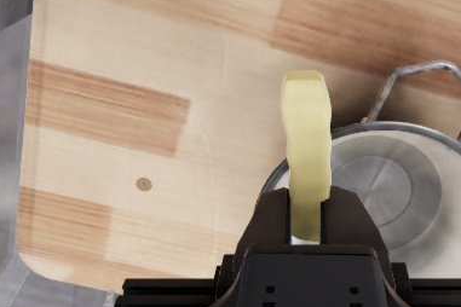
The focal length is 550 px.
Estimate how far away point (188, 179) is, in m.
0.24
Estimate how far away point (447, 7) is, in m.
0.21
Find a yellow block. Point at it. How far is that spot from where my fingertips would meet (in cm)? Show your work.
Where the fingertips would meet: pixel (309, 215), depth ~ 18.5 cm
Yellow block: pixel (309, 154), depth ~ 16.4 cm
Ahead = object depth - fingertip depth = 16.4 - 18.5 = -2.1 cm
Right of the fingertips ~ 0.0 cm
Down from the fingertips ~ -2.2 cm
Total distance = sqrt(ahead**2 + right**2 + down**2) = sqrt((-2.1)**2 + 0.0**2 + (-2.2)**2) = 3.0 cm
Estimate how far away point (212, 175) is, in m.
0.24
